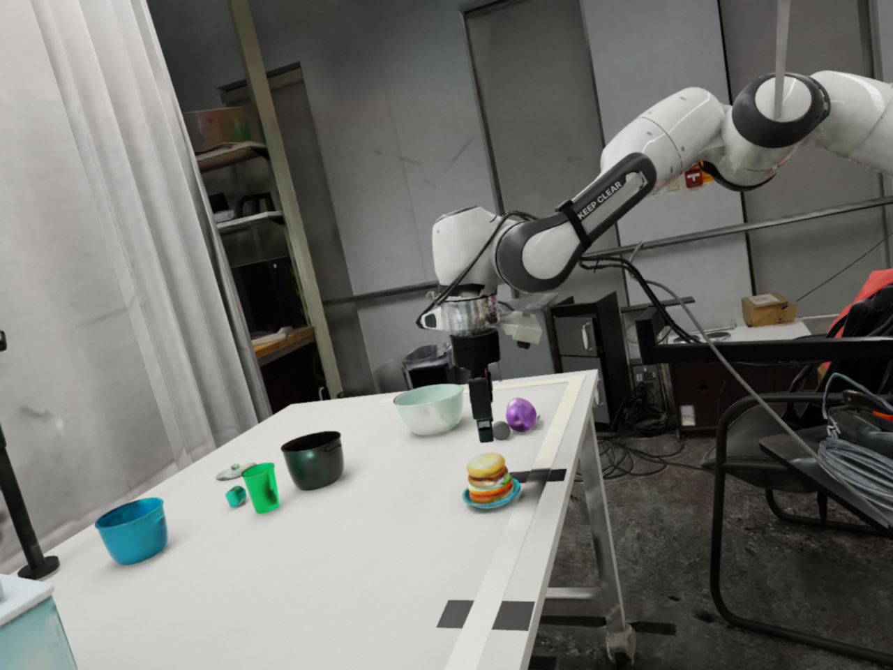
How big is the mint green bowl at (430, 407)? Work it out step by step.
Physical size ≈ 14.2 cm
Edges: (400, 416), (463, 403)
Size in pixels = √((463 − 400)² + (416 − 403)²) = 64 px
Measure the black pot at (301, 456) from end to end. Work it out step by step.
Physical size ≈ 10.9 cm
Edges: (288, 470), (343, 451)
Size in pixels = √((343 − 288)² + (470 − 451)²) = 58 px
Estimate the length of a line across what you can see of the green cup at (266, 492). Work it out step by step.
Physical size ≈ 9.1 cm
Edges: (255, 464), (273, 509)
Size in pixels = √((273 − 255)² + (509 − 464)²) = 48 px
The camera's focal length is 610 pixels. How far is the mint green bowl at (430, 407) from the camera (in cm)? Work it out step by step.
Depth = focal length × physical size / size in pixels = 610 × 14.2 / 64 = 135.3 cm
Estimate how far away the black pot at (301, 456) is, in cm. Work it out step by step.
Depth = focal length × physical size / size in pixels = 610 × 10.9 / 58 = 114.6 cm
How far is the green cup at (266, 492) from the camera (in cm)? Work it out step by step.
Depth = focal length × physical size / size in pixels = 610 × 9.1 / 48 = 115.6 cm
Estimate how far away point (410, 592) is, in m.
0.776
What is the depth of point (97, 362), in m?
1.484
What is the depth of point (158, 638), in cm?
79.0
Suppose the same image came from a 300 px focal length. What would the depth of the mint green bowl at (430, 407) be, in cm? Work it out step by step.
Depth = focal length × physical size / size in pixels = 300 × 14.2 / 64 = 66.6 cm
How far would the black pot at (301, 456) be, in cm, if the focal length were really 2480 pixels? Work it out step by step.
Depth = focal length × physical size / size in pixels = 2480 × 10.9 / 58 = 466.1 cm
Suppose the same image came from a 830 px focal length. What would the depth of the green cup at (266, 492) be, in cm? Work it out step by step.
Depth = focal length × physical size / size in pixels = 830 × 9.1 / 48 = 157.4 cm
